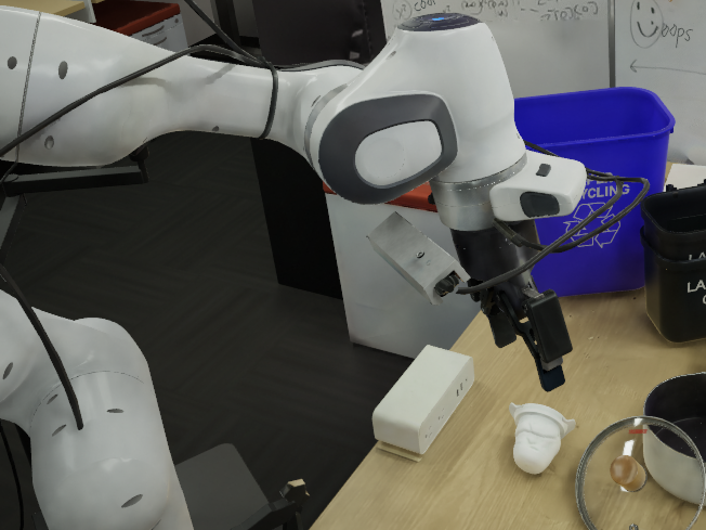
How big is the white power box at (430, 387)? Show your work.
Physical size ≈ 17.1 cm
Endpoints: (390, 444), (455, 352)
Size in the image = √((455 − 390)² + (444 − 352)²) = 113 px
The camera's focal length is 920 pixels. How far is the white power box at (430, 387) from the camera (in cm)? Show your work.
Distance from the camera = focal length × physical size ÷ size in the image = 920 × 17.1 ÷ 113 = 139.2 cm
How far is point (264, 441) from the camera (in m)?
2.400
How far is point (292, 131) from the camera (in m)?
0.805
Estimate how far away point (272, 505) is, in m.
1.176
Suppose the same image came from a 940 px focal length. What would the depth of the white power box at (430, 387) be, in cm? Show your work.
Distance from the camera = focal length × physical size ÷ size in the image = 940 × 17.1 ÷ 113 = 142.2 cm
